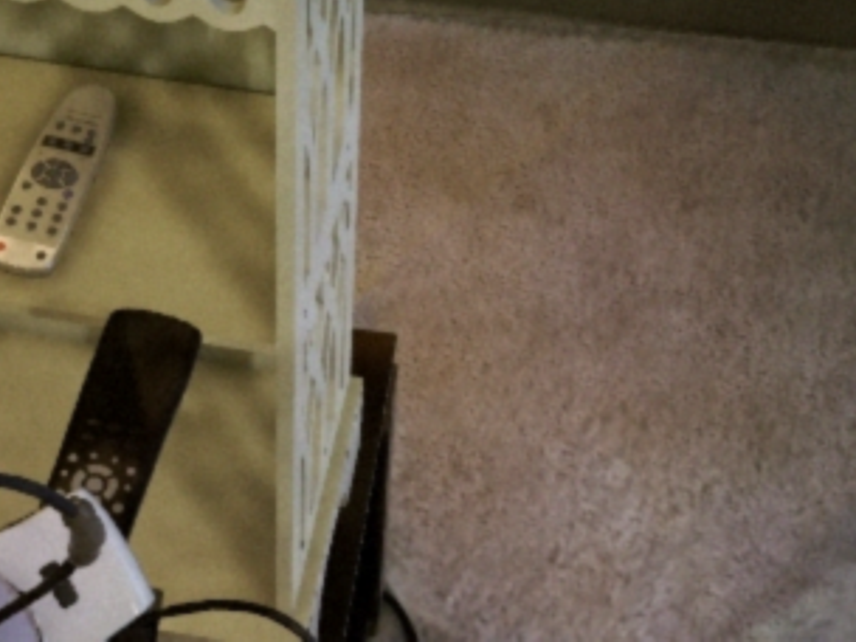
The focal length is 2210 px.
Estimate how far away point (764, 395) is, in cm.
238.5
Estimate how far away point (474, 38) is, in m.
2.76
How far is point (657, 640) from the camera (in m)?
2.17
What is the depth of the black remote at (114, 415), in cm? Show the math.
Actual size ≈ 5.6 cm
Opposite edges: (76, 401), (168, 436)
Apparent size = sqrt((168 - 76)^2 + (436 - 401)^2) = 98 px
Distance from the camera = focal length * actual size / apparent size = 2210 * 5.6 / 98 = 126.3 cm
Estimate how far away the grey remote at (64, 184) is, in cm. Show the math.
Actual size ≈ 5.1 cm
Opposite edges: (22, 165), (89, 195)
Apparent size = sqrt((89 - 22)^2 + (195 - 165)^2) = 73 px
Distance from the camera = focal length * actual size / apparent size = 2210 * 5.1 / 73 = 154.4 cm
